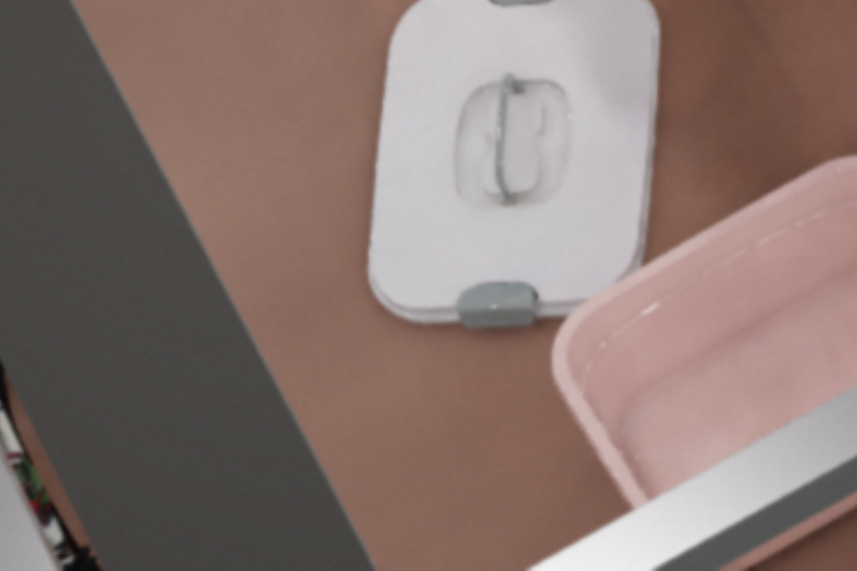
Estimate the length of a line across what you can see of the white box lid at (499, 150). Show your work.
Actual size ≈ 24.6 cm
Edge pixels: (378, 142), (652, 161)
Apparent size = √((652 − 378)² + (161 − 142)²) = 275 px
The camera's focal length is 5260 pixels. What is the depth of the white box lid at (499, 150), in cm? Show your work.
Distance from the camera = focal length × actual size / apparent size = 5260 × 24.6 / 275 = 470.5 cm
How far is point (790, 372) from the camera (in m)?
4.339
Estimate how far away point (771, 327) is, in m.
4.363
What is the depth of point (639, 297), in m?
4.268
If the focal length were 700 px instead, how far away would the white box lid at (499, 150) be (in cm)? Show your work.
Distance from the camera = focal length × actual size / apparent size = 700 × 24.6 / 275 = 62.6 cm
